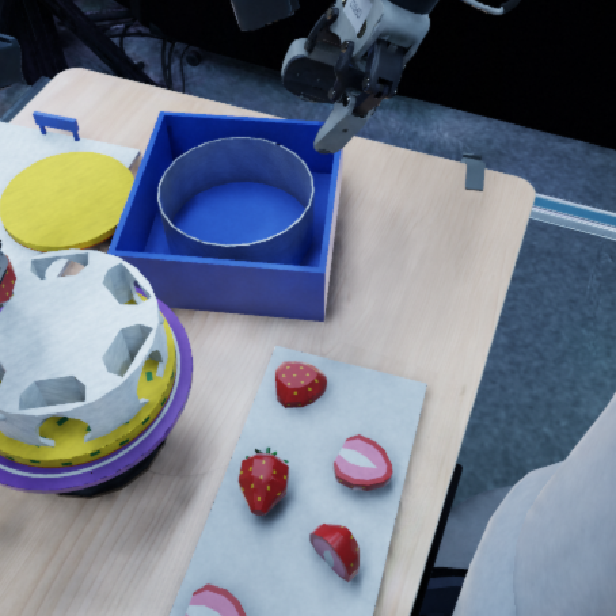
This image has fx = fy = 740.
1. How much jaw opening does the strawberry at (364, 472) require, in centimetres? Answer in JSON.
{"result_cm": 4}
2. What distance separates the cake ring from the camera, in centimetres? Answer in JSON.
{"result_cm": 77}
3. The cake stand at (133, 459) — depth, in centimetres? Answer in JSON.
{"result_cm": 51}
